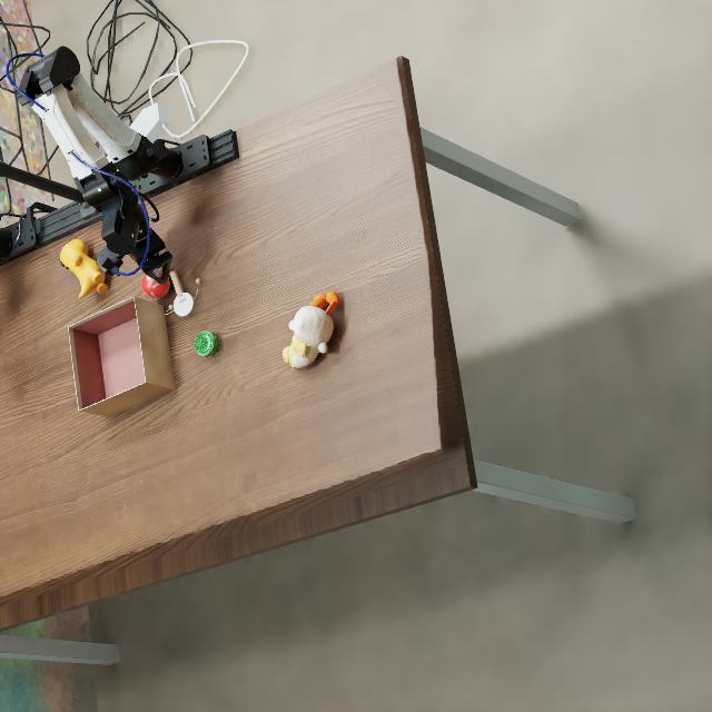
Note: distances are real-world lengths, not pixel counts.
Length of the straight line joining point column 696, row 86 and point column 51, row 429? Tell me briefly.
Around 1.59 m, point to point.
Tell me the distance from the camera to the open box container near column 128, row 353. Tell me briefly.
About 4.10 m from the camera.
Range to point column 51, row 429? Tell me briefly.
Depth: 4.20 m.
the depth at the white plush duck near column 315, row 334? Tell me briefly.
3.74 m.
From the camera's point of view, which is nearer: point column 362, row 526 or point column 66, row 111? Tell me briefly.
Point column 66, row 111, I think.
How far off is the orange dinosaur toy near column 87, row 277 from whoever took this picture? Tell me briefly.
Depth: 4.13 m.
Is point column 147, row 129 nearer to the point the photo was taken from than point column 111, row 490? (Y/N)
N
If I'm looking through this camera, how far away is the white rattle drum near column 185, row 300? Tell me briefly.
That's 4.02 m.
